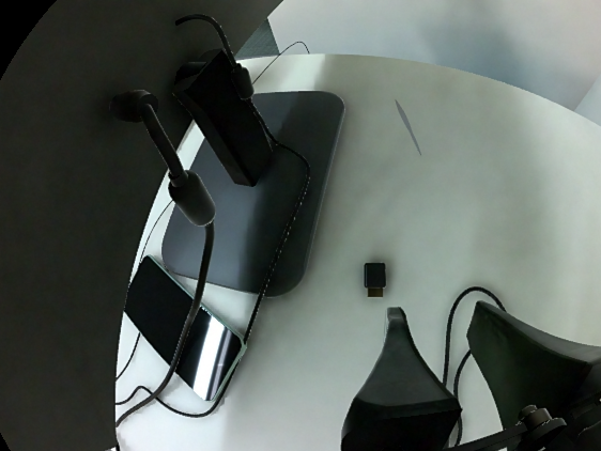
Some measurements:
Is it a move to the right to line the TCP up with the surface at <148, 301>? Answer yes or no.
No
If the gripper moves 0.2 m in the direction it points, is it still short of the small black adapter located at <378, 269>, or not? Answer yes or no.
No
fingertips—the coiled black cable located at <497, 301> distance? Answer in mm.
109 mm
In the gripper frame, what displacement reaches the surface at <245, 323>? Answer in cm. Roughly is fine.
Left by 13 cm, down by 6 cm, forward by 8 cm
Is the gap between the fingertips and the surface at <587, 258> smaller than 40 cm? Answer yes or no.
Yes
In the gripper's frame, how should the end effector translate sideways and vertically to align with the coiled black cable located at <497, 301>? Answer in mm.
Right by 83 mm, down by 31 mm
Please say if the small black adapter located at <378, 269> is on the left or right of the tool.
Left
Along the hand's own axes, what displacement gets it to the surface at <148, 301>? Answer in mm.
Left by 239 mm, down by 50 mm, forward by 85 mm
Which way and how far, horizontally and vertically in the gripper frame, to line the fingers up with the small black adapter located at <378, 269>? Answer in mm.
Left by 17 mm, down by 10 mm
